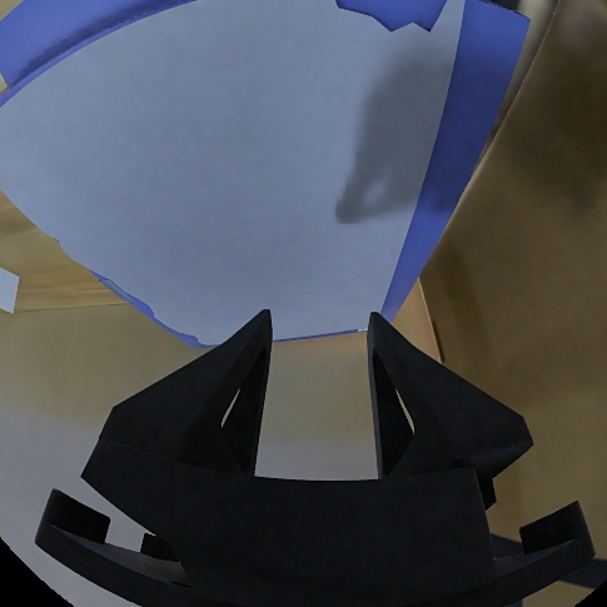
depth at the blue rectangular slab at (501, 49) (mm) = 55
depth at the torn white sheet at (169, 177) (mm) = 102
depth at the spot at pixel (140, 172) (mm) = 97
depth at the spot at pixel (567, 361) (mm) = 124
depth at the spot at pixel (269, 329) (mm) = 115
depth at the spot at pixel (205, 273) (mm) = 175
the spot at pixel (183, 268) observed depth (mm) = 167
